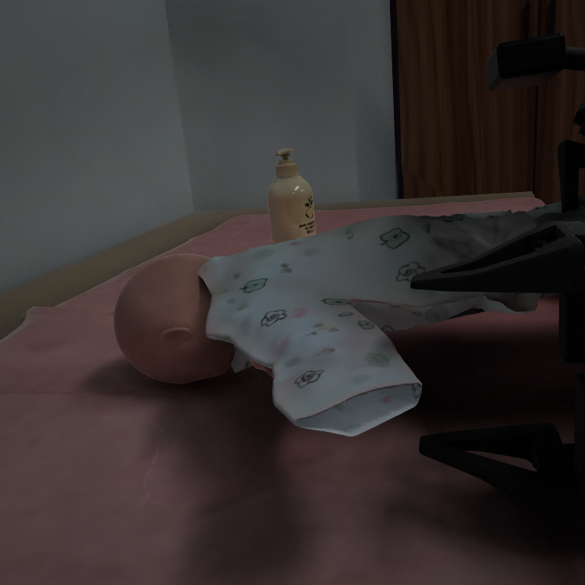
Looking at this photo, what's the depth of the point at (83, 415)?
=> 0.46 m
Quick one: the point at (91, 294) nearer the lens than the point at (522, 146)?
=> yes
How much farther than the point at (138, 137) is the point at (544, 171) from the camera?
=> 0.56 m
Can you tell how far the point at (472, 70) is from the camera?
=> 1.78 m
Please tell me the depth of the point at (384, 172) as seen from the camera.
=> 1.72 m
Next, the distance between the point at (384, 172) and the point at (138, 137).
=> 0.78 m
